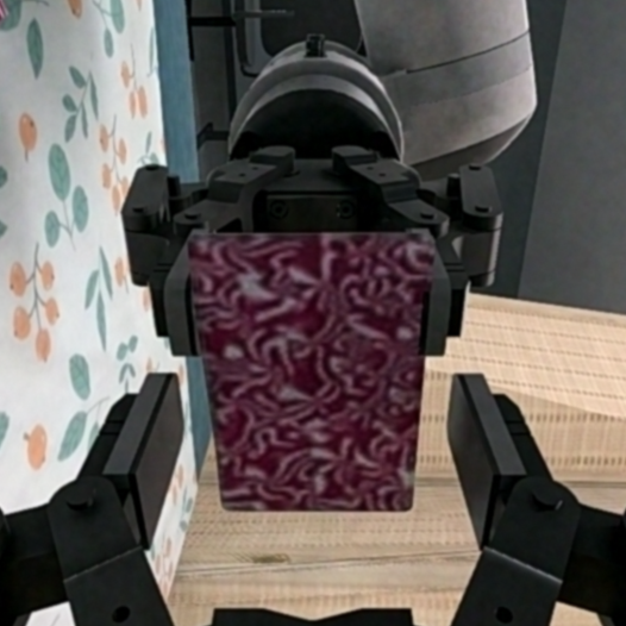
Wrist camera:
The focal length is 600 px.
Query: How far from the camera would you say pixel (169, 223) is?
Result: Roughly 18.9 cm
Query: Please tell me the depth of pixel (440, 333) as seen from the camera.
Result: Roughly 14.6 cm
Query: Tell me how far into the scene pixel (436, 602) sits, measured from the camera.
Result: Roughly 72.7 cm
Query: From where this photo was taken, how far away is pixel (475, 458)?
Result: Roughly 13.2 cm
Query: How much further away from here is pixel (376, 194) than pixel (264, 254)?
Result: Roughly 5.6 cm
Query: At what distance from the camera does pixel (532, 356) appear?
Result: Roughly 106.1 cm
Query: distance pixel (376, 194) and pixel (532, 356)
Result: Roughly 94.9 cm
